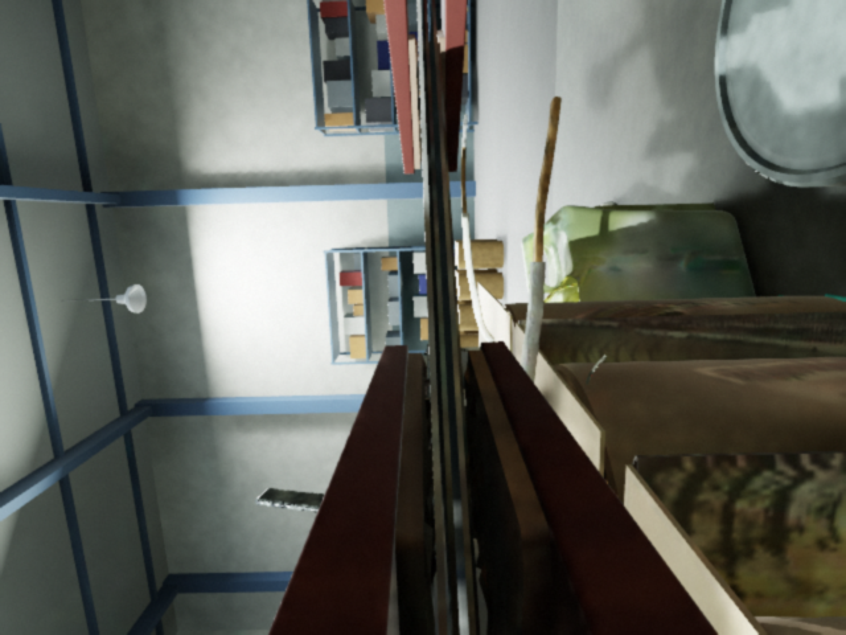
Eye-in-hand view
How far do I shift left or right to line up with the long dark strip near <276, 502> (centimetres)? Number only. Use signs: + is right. -13.5
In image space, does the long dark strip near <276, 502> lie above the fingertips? no
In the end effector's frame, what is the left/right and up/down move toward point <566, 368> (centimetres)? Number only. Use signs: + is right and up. [+10.2, -9.3]
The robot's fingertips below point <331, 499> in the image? no
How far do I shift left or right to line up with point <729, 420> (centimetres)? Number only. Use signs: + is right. +17.8
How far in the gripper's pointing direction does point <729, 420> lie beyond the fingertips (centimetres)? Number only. 18.9
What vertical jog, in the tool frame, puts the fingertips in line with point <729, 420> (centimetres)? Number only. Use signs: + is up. -9.9
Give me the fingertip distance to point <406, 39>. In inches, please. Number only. 4.7
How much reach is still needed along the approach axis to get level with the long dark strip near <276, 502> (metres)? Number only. 0.311
